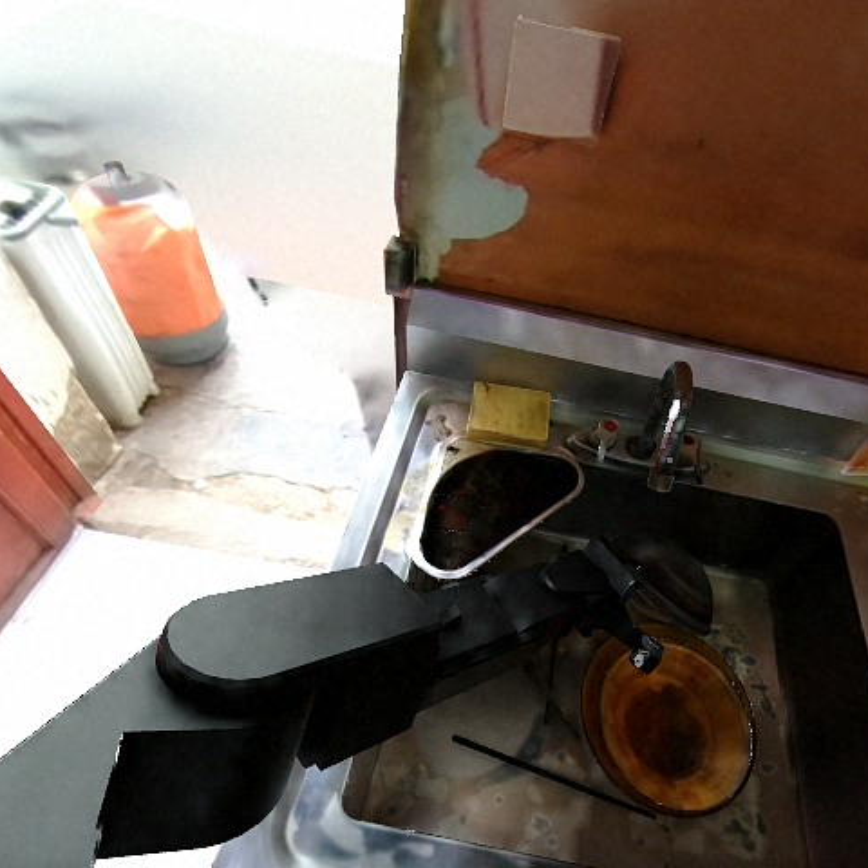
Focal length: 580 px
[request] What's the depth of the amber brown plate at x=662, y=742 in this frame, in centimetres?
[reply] 66.6
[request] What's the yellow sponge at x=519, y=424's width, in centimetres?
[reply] 9.6
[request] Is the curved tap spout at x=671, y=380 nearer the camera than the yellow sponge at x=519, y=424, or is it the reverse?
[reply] curved tap spout
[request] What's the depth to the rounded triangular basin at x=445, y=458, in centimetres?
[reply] 69.0
